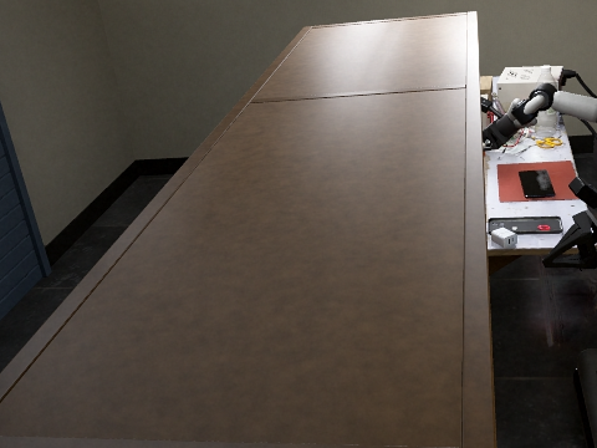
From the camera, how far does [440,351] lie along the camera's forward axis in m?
0.751

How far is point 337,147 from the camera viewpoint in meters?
1.318

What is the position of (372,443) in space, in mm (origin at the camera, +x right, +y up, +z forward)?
(62, -182, 647)

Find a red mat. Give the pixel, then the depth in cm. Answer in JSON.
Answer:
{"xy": [511, 188], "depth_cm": 209.0}

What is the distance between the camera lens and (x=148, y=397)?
74.7 cm

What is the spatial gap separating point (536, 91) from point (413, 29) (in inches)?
14.40

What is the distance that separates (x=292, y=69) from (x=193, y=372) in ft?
3.951

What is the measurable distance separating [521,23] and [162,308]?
11.417 feet

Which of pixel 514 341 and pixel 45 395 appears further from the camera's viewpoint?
pixel 514 341

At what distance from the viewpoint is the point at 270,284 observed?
3.009ft

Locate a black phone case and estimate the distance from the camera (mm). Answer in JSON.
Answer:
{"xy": [554, 220], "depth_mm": 1887}

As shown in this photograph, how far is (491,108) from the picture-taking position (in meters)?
2.142

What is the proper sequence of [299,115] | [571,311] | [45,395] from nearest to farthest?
[45,395]
[299,115]
[571,311]

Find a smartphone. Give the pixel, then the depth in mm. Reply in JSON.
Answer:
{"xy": [535, 184], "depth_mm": 2069}

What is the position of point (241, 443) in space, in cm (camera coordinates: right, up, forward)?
(-4.8, -18.7, 66.6)

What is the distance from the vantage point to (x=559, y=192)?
6.660 feet

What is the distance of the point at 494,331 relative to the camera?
276.9 centimetres

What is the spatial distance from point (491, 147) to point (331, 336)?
4.883ft

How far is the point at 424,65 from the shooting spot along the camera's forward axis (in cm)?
173.4

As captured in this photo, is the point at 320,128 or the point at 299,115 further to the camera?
the point at 299,115
